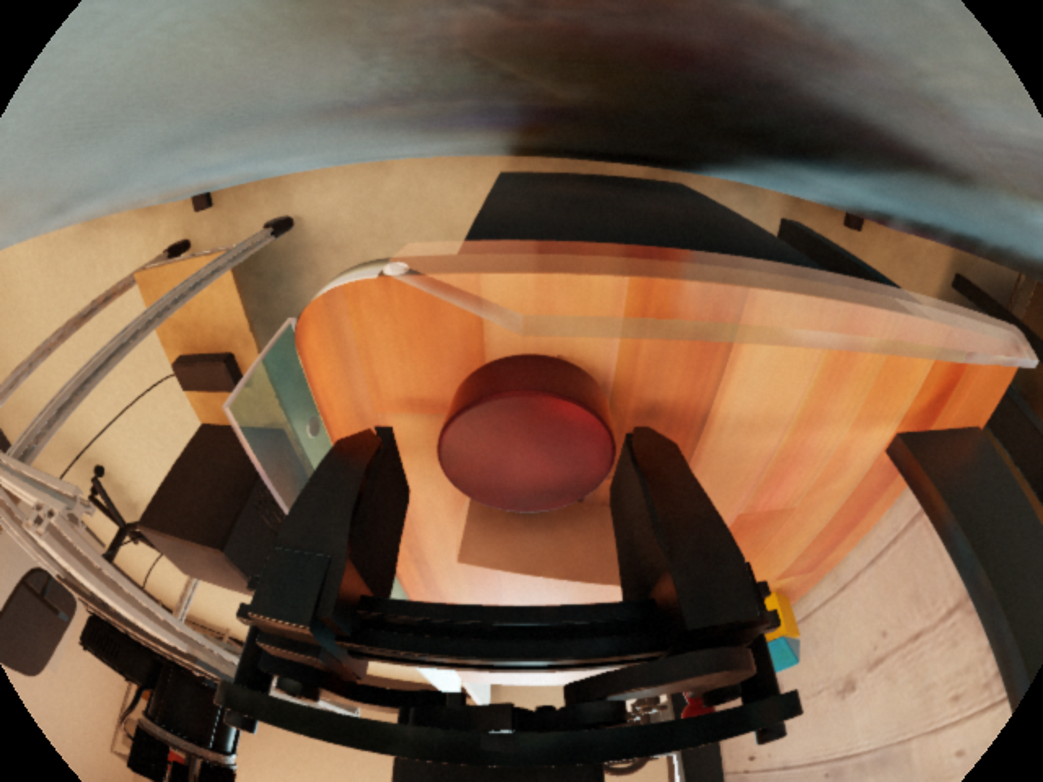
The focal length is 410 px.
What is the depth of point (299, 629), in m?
0.05
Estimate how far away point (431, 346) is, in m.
0.09
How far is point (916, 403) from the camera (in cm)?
9.8
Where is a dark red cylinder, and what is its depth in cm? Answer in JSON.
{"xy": [499, 452], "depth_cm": 8.7}
